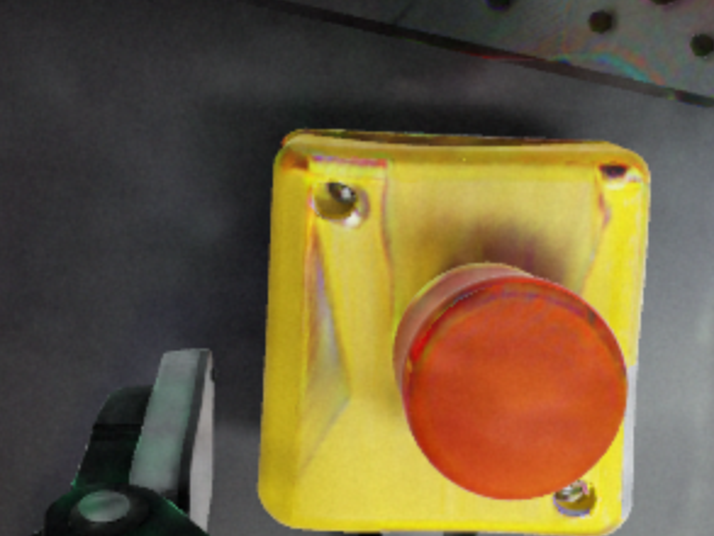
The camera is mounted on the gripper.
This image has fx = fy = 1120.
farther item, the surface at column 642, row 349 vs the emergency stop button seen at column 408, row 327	surface at column 642, row 349
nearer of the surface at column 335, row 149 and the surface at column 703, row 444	surface at column 335, row 149
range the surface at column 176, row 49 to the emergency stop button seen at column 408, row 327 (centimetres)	10.6
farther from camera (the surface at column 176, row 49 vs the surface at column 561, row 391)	surface at column 176, row 49
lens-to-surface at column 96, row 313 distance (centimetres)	27.7
